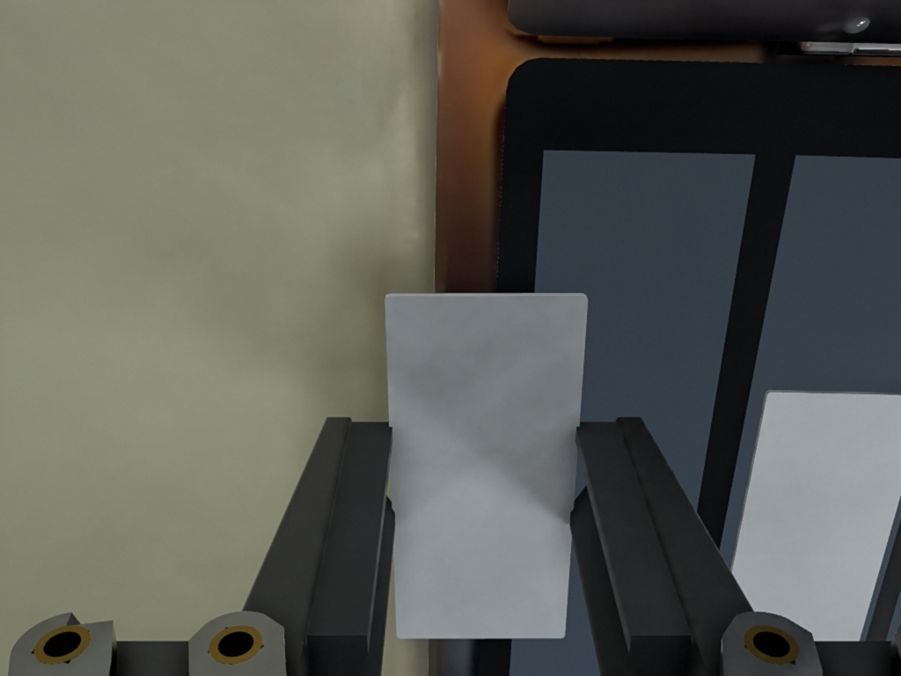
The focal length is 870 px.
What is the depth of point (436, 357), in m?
0.15
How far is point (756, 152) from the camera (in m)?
0.17
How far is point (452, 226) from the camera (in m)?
0.17
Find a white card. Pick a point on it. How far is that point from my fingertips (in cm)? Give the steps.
Where the fingertips would meet: pixel (483, 473), depth ≈ 16.1 cm
White card: pixel (472, 529), depth ≈ 16.5 cm
Ahead = object depth - fingertip depth = 16.5 - 16.1 = 0.4 cm
Right of the fingertips ≈ -0.2 cm
Down from the fingertips ≈ 1.1 cm
Total distance = √(ahead² + right² + down²) = √(0.4² + (-0.2)² + 1.1²) = 1.2 cm
